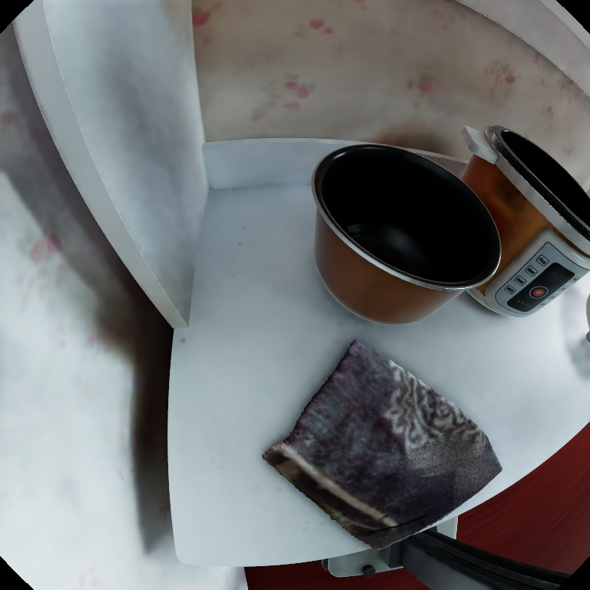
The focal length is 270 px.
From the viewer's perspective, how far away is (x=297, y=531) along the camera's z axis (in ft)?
0.702

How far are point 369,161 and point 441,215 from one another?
0.127m

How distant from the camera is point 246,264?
0.376 m

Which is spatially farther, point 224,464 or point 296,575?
point 296,575

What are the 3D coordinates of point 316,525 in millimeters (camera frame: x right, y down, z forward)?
(24, 249, 219)

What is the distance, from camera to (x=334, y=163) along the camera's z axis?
0.945ft

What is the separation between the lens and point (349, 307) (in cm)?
30.3

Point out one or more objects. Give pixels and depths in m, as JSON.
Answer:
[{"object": "patterned towel", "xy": [407, 482], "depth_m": 0.225}]

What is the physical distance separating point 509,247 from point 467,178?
124 millimetres

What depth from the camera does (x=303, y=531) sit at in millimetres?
214

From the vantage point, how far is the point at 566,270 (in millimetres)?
222

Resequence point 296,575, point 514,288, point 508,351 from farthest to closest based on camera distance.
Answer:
point 296,575 → point 508,351 → point 514,288

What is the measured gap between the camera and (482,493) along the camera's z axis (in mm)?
229

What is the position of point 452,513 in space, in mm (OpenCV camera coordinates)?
(197, 273, 219)

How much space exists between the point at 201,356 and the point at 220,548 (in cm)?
23.2

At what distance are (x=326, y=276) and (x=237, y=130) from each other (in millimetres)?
304

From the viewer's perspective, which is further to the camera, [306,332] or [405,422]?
[306,332]

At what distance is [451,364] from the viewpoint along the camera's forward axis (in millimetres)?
321
